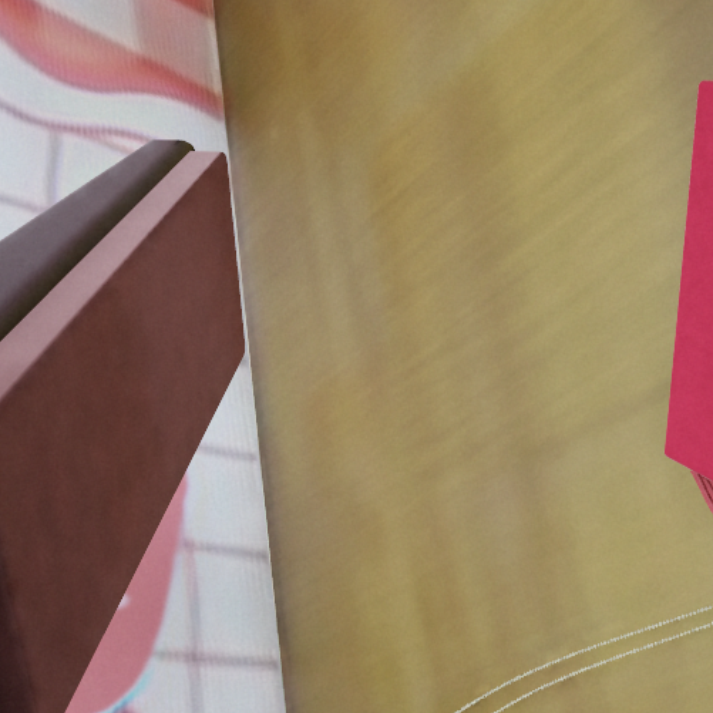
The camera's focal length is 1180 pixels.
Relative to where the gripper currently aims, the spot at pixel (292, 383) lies 0.075 m left and 0.144 m down.
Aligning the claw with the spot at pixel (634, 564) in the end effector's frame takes 0.037 m right and 0.132 m down.
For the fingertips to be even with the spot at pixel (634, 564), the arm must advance 0.153 m.
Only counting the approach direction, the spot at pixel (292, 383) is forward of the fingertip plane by 0.294 m.
